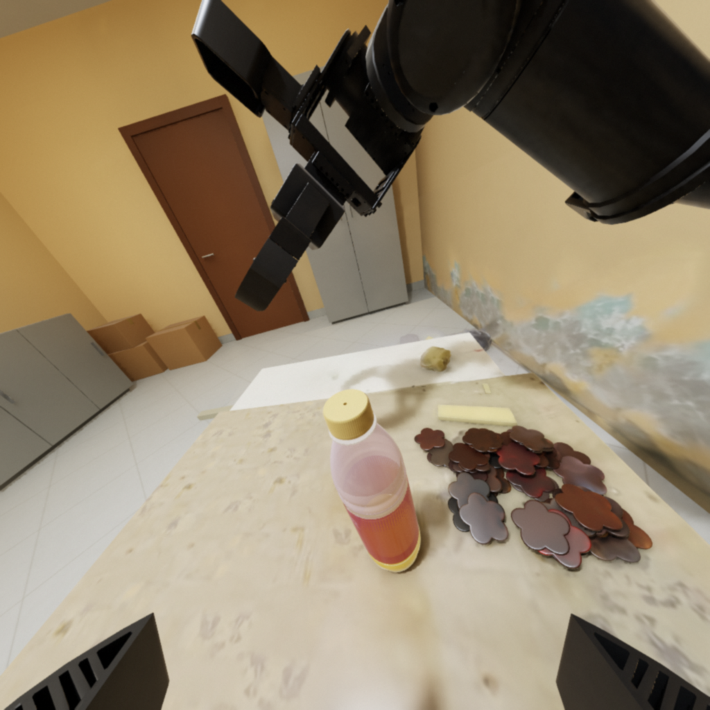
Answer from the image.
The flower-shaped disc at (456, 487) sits 0.246 m from the camera.
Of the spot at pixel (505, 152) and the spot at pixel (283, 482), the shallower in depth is the spot at pixel (283, 482).
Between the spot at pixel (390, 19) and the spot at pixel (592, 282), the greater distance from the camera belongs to the spot at pixel (592, 282).
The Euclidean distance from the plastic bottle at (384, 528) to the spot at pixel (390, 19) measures 0.330 m.
